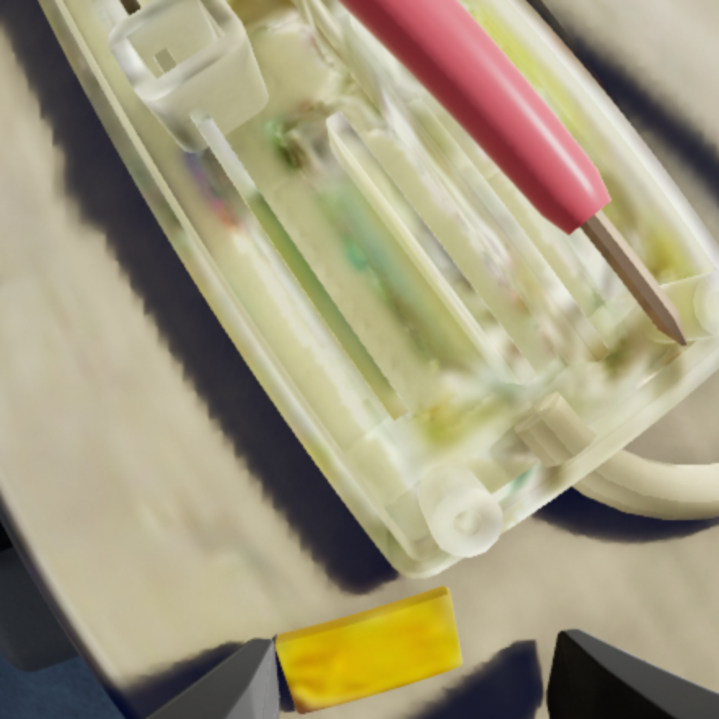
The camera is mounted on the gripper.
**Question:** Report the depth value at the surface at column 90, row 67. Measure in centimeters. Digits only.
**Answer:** 7.3

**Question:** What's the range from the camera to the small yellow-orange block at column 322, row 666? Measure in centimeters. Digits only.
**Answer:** 7.9

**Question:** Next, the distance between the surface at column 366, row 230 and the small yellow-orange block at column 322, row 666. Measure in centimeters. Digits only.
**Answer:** 6.1

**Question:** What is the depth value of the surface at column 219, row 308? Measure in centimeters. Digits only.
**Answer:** 7.2

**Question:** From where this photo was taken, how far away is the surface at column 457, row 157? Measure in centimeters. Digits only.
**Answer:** 6.9

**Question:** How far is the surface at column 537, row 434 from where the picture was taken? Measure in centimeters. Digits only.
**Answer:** 7.4

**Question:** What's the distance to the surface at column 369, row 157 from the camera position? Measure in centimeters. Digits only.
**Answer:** 6.9

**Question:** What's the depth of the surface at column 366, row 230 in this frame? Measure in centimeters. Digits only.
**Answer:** 8.1

